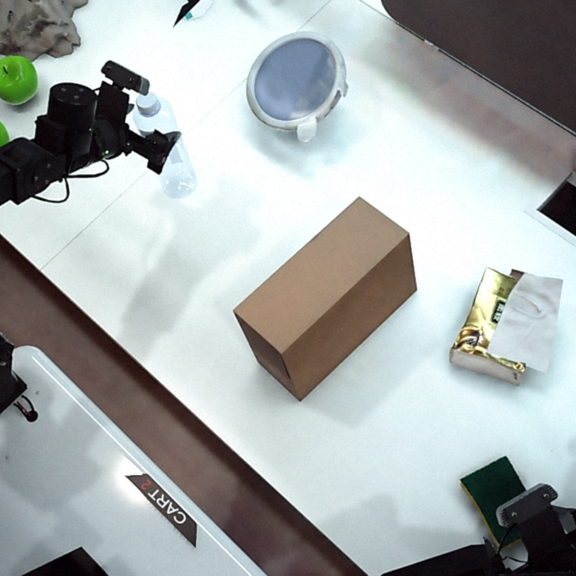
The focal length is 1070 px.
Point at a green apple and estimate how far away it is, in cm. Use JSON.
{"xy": [9, 83], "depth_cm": 177.1}
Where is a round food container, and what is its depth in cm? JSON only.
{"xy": [305, 82], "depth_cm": 163.5}
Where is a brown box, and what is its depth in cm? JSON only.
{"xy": [306, 338], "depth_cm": 137.6}
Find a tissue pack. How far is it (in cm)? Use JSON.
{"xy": [518, 321], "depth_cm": 142.7}
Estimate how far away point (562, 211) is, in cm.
168.0
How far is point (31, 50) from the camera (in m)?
1.854
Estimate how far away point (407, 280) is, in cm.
149.4
